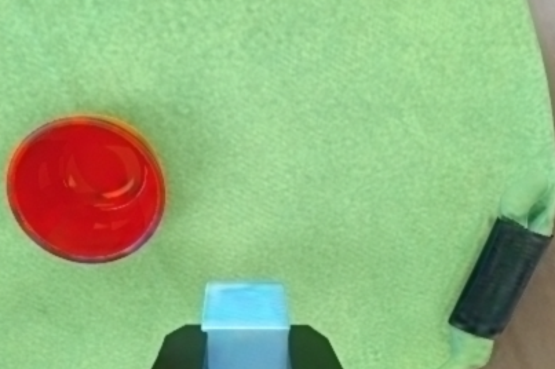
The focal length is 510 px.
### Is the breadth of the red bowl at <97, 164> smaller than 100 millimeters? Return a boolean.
true

